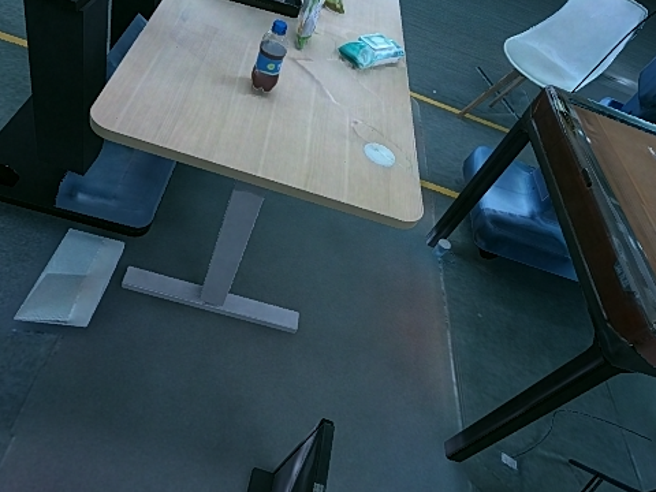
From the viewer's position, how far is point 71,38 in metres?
1.153

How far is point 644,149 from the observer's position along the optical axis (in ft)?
5.346

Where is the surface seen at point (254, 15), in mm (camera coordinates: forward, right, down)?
(1373, -204, -637)

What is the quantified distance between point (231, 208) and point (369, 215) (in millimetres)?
409

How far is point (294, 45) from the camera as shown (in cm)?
134.2

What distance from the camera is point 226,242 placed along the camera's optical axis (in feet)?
4.445

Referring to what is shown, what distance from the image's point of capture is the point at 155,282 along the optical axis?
60.74 inches

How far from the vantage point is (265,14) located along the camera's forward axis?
1.401 metres

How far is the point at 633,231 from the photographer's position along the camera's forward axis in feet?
4.168

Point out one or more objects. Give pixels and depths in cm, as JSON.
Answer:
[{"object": "black tray", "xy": [291, 2], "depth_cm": 150.0}, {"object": "teal wet wipes pack", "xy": [365, 56], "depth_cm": 135.7}, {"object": "cola bottle", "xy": [265, 78], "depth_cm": 111.2}]

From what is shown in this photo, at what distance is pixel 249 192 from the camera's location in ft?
3.991

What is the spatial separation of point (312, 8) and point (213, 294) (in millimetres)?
855

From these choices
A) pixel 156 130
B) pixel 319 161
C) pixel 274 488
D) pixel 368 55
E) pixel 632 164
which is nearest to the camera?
pixel 156 130

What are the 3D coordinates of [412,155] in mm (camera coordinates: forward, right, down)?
(1198, 196, -215)

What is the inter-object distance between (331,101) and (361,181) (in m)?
0.276

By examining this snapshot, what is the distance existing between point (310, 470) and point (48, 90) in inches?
45.00

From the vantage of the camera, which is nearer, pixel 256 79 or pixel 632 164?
pixel 256 79

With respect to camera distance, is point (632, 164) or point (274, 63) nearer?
point (274, 63)
